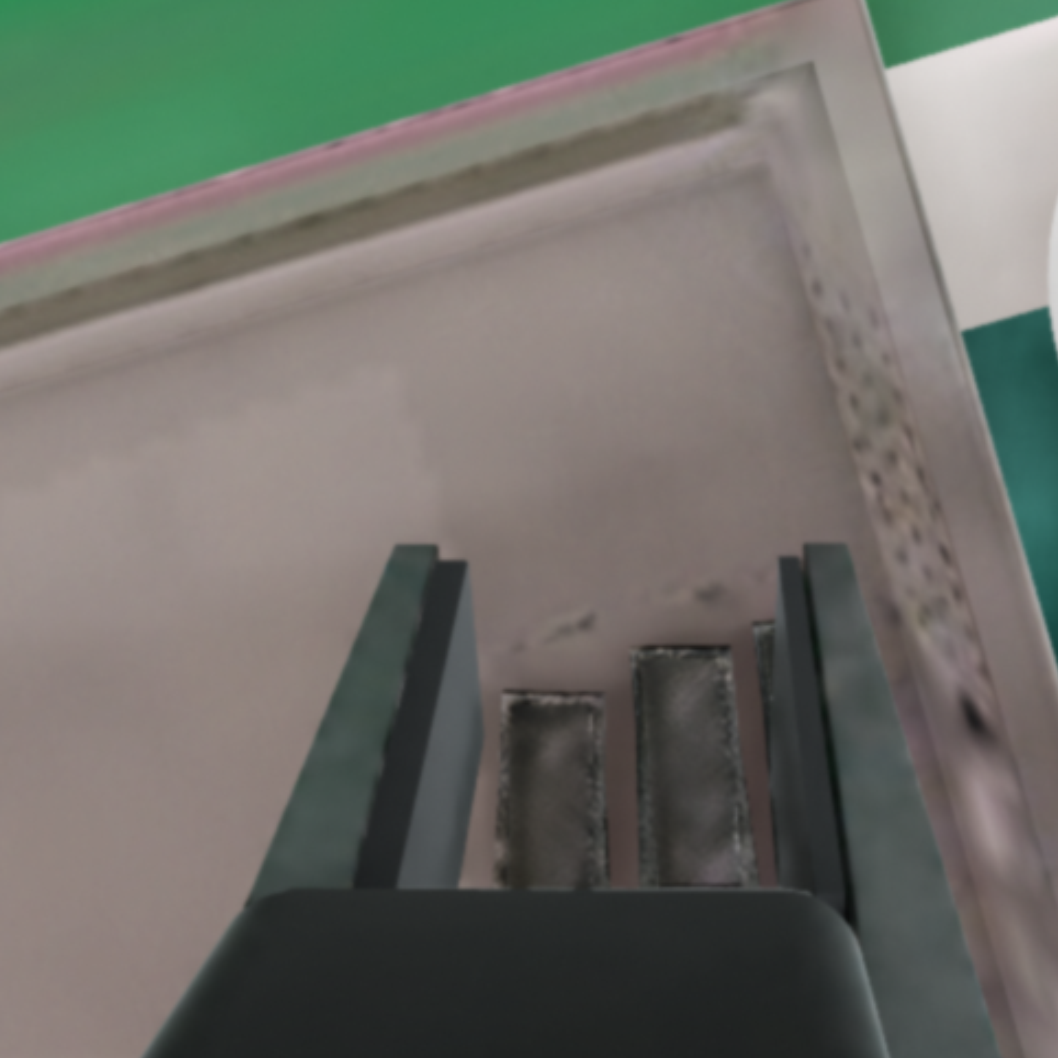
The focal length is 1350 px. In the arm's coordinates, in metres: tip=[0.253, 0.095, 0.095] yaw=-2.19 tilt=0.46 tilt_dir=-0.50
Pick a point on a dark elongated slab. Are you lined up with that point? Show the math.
Dark elongated slab: at (534, 848)
Going straight down, the gripper lands at: (669, 530)
Error right in the image ≈ -0.020 m
Error up in the image ≈ -0.048 m
Image right, in the arm's axes = (cos(yaw), sin(yaw)) = (cos(-2.19), sin(-2.19)) = (-0.580, -0.814)
Image up, in the arm's axes = (-sin(yaw), cos(yaw)) = (0.814, -0.580)
Move = error right × image right + error up × image up = -0.020 × (-0.580, -0.814) + (-0.048) × (0.814, -0.580) = (-0.027, 0.044) m
New position = tip + move = (0.253, 0.095) + (-0.027, 0.044) = (0.226, 0.139) m
Distance to move = √((-0.027)² + 0.044²) = 0.052 m
Lined up (within 0.02 m)? 0.052 ≥ 0.02, so no
